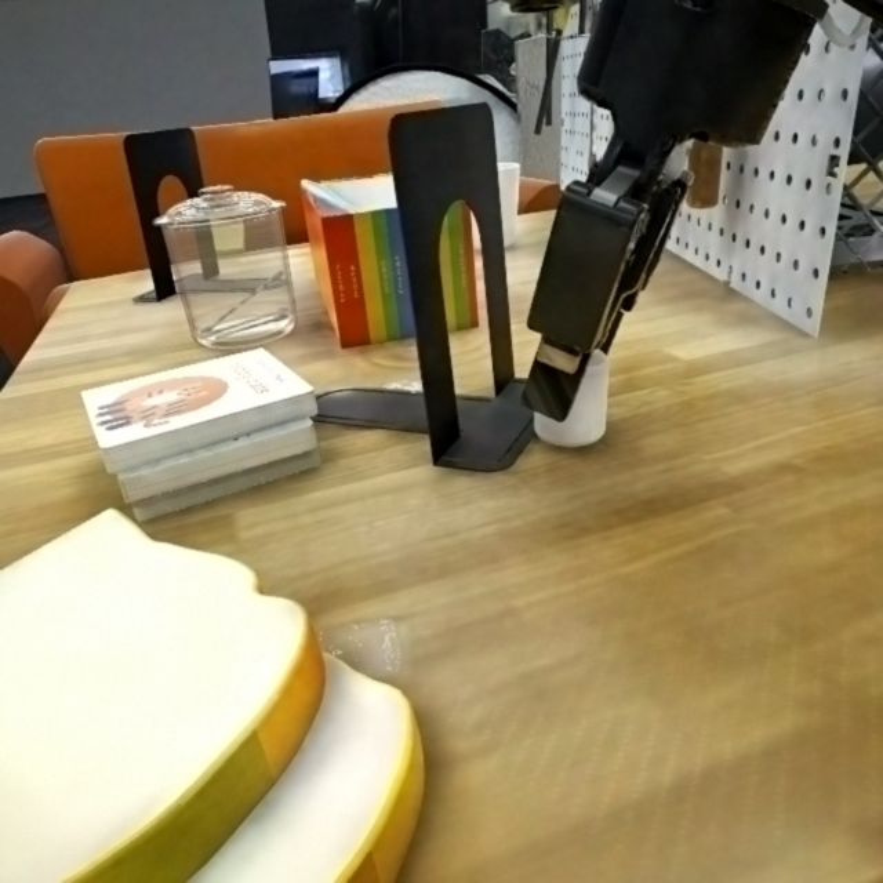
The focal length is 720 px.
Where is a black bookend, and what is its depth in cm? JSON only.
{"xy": [460, 427], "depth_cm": 38.1}
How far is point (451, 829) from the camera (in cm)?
17.5
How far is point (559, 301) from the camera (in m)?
0.266
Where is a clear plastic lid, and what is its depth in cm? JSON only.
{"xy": [257, 204], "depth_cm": 52.6}
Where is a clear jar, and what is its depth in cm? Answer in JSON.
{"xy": [250, 260], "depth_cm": 52.7}
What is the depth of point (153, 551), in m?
0.230
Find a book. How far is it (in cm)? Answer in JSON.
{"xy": [286, 439], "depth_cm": 34.0}
